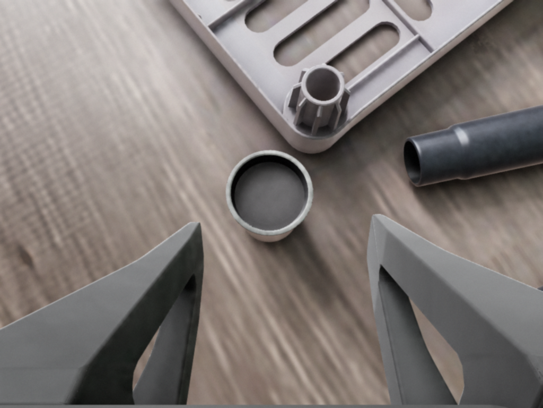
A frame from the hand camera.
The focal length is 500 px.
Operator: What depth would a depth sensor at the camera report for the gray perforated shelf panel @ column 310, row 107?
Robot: roughly 16.6 cm
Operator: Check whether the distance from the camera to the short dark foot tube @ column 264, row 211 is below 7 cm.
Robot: no
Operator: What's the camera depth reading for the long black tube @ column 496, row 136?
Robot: roughly 18.0 cm
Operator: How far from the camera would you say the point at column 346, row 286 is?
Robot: roughly 19.1 cm
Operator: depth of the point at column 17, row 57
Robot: roughly 20.8 cm
